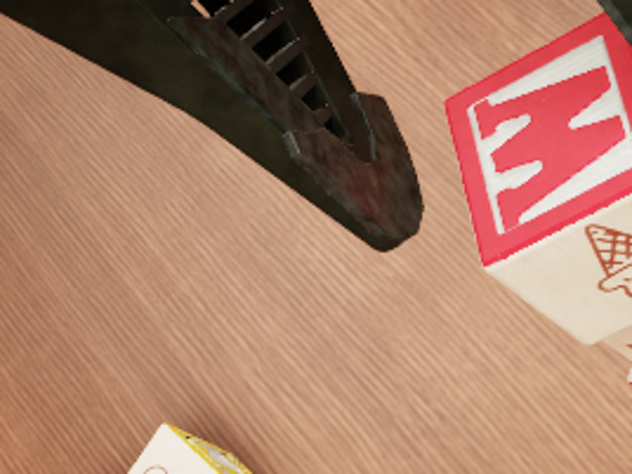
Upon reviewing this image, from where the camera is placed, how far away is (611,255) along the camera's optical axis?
11.00 inches

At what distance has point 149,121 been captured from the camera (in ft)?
2.22

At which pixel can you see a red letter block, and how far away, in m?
(614,185), 0.270 m

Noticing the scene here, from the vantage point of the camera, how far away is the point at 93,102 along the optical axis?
2.291ft

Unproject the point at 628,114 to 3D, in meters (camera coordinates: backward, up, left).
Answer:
(-0.273, 0.016, -0.042)

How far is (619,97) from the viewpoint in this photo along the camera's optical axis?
0.907 ft

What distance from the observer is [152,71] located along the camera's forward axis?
0.886 feet

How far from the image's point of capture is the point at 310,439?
0.58 meters

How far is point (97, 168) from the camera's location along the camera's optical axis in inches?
26.92

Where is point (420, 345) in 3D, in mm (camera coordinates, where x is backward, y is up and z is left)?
(-572, -30, -29)

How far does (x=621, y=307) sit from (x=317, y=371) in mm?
305

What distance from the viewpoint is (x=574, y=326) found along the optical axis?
0.961 ft
